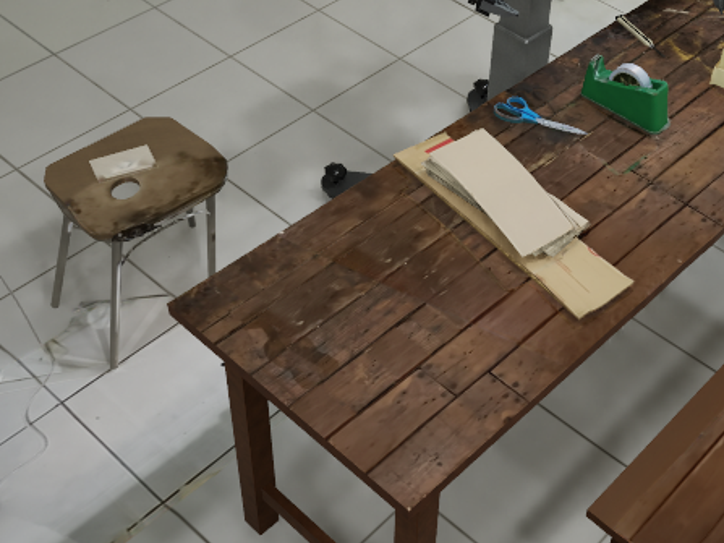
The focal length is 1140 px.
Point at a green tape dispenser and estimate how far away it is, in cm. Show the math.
Position in the image: (634, 102)
Endpoints: (584, 77), (667, 111)
Apparent span = √((667 - 584)² + (111 - 77)²) = 90 px
Physical span ≈ 20.1 cm
Depth = focal length × physical span / apparent span = 1140 × 20.1 / 90 = 254.6 cm
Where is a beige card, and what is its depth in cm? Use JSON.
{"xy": [473, 164], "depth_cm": 229.0}
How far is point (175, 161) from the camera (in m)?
2.795
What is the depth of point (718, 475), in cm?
223.3
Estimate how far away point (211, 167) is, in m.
2.790
